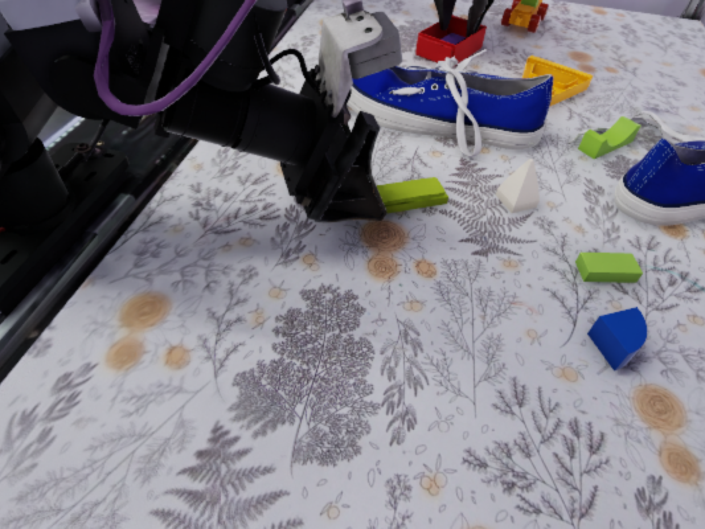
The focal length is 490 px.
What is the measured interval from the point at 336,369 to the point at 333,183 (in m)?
0.148

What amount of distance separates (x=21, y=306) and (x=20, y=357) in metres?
0.043

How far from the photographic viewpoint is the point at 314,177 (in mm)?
422

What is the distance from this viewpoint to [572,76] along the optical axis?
2.238 ft

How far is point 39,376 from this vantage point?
0.356m

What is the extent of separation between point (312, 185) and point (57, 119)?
35.6cm

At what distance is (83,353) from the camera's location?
370 millimetres

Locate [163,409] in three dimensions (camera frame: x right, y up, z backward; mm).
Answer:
(-132, -101, -343)

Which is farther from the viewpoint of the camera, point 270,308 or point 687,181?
point 687,181

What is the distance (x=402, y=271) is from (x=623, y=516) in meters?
0.240

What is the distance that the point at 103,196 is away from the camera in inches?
18.95

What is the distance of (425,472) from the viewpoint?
1.049 feet

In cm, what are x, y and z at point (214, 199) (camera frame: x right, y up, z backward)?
(-13.9, 6.6, -49.5)

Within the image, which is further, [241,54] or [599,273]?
[599,273]

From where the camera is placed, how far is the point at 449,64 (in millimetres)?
584

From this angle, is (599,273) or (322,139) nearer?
(322,139)

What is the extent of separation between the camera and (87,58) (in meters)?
0.309

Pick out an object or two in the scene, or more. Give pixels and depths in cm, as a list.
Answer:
- white block [516, 189]: 48.8 cm
- blue shoe [396, 91]: 58.7 cm
- blue block [627, 332]: 37.0 cm
- green curved block [624, 128]: 58.7 cm
